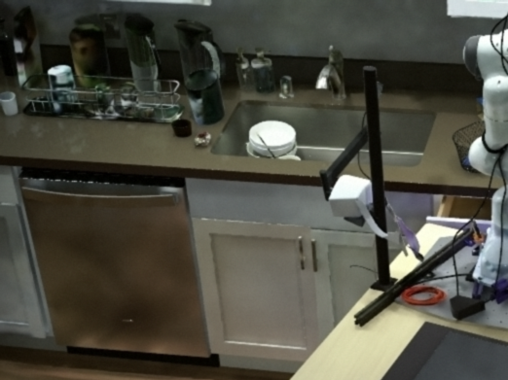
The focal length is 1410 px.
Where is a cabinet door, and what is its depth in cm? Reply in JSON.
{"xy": [240, 256], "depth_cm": 485.2}
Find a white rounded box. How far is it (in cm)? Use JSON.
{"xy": [352, 197], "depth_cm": 397.1}
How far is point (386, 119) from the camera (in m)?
4.98
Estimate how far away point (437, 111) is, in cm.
490.8
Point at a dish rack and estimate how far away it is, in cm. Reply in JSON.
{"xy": [161, 114], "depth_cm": 498.8}
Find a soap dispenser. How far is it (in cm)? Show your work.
Pixel: (261, 75)
Edges: (259, 47), (265, 93)
Apparent size = √((265 − 259)² + (93 − 47)²) = 46 px
True size ≈ 17.2 cm
Depth = focal length × true size ÷ apparent size = 1410 × 17.2 ÷ 46 = 527.2 cm
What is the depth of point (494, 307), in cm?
400.3
